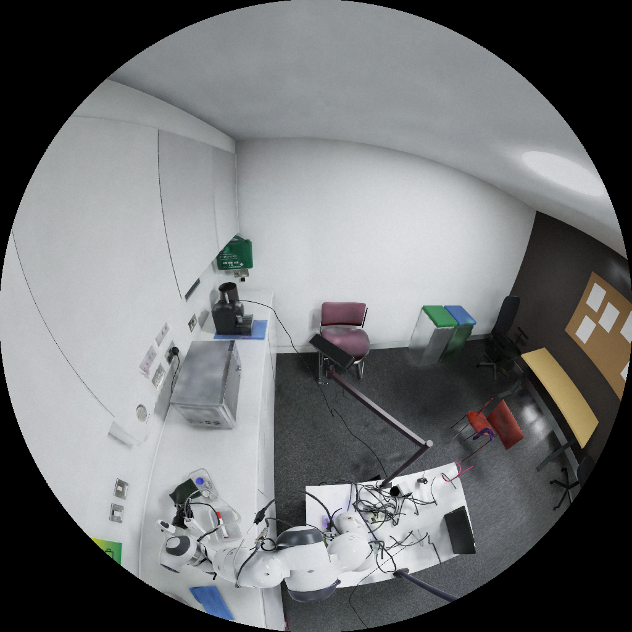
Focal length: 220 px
Guess how far point [318, 408] is from the lens.
[A] 1.0 m [B] 2.1 m
Answer: [B] 2.1 m
Find the distance between point [195, 315] and the black rectangular slab near [453, 516].
[A] 1.1 m [B] 0.3 m [C] 0.6 m [D] 2.1 m
Answer: [D] 2.1 m
Which is the closer of the two, the coffee machine near [223, 312] or the white wall panel near [93, 238]?
[A] the white wall panel [B] the coffee machine
Answer: [A] the white wall panel
The black rectangular slab near [453, 516] is it farther from camera than point [298, 427]?
[A] No [B] Yes
Answer: [A] No
Depth estimate for the silver microwave oven near [218, 379], please.
[A] 1.9 m [B] 0.5 m [C] 0.2 m [D] 1.0 m
Answer: [D] 1.0 m
What's the depth of point [342, 428] in this frame?
[A] 1.1 m [B] 1.9 m
Answer: [B] 1.9 m
How far does point [433, 476] lie from the point of view of this shot?
[A] 0.9 m [B] 1.7 m
Answer: [A] 0.9 m
closest to cam between point [197, 324] and point [212, 111]?
[A] point [197, 324] [B] point [212, 111]
Answer: [B] point [212, 111]
